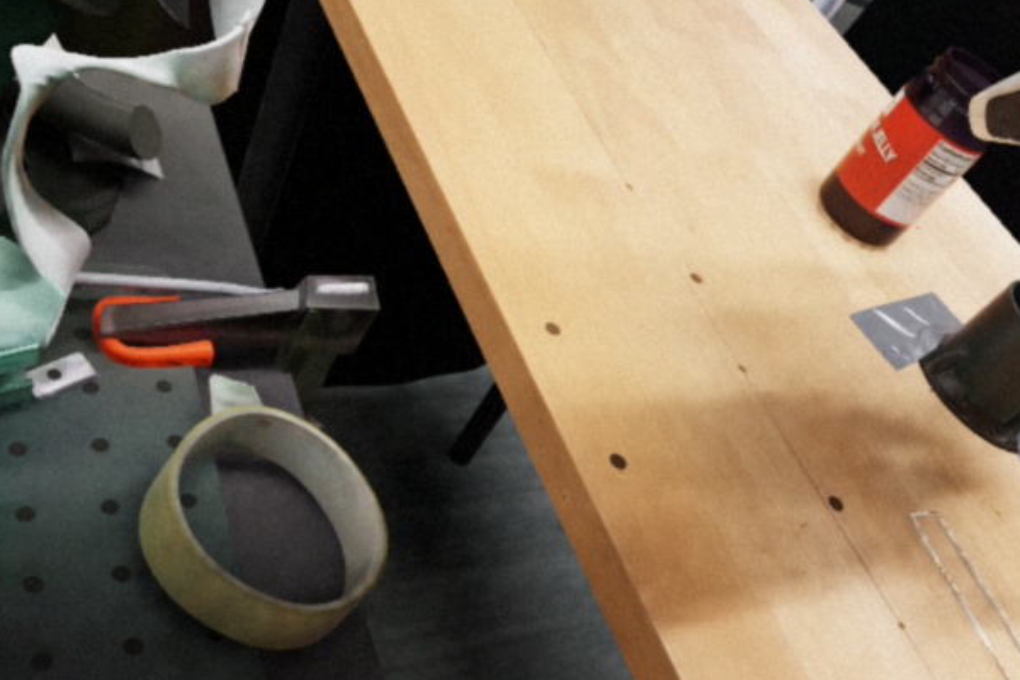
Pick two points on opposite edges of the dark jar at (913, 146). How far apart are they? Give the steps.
Real size: about 7.0 cm
Edges: (879, 114), (953, 183)
Size in pixels = sqrt((953 - 879)^2 + (183 - 114)^2) = 101 px
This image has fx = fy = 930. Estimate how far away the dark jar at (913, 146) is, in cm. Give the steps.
Depth = focal length * real size / size in pixels = 930 * 7.0 / 101 = 64.5 cm
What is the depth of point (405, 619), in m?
1.33
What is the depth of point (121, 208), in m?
0.41
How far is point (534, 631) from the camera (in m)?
1.41
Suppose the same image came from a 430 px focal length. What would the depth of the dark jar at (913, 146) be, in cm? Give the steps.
Depth = focal length * real size / size in pixels = 430 * 7.0 / 101 = 29.8 cm
